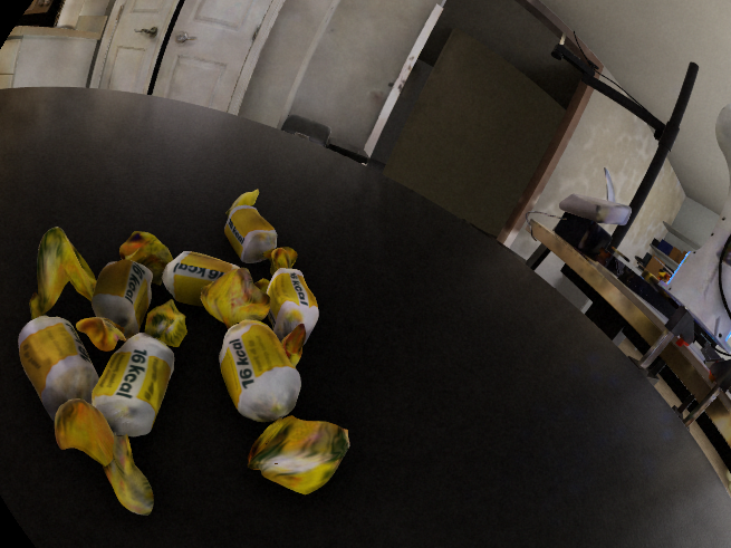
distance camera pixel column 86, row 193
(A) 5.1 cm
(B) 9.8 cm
(B) 9.8 cm
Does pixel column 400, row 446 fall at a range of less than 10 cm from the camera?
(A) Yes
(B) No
(A) Yes
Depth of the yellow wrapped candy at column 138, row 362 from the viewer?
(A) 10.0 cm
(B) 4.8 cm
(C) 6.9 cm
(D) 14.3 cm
(B) 4.8 cm
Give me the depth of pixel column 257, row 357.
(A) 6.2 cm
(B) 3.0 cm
(A) 6.2 cm
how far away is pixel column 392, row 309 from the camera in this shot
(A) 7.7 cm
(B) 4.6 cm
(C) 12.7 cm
(C) 12.7 cm
